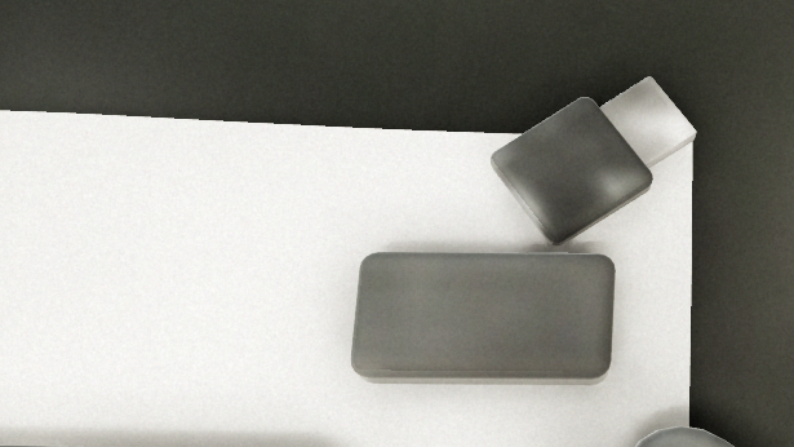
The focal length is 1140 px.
Give your best guess for how wide the small adapter is. Answer in centimeters. Reply in plain English.
I'd put it at 2.3 centimeters.
In the actual world, the small adapter @ x=520, y=308 is how far from the small dongle @ x=581, y=150 (centimeters)? Reply in plain English.
It comes to 3.3 centimeters.
Could you tell me the width of the small dongle (centimeters)? Reply in plain English.
2.2 centimeters wide.
Measure the small dongle for me, longest side. Answer in centimeters. Reply in plain English.
I'd say 3.4 centimeters.
Okay, and how long is the small adapter (centimeters)? Reply in plain English.
4.4 centimeters, roughly.
What's the distance to the small dongle from the camera position (centimeters)? Reply in plain English.
Approximately 20.7 centimeters.
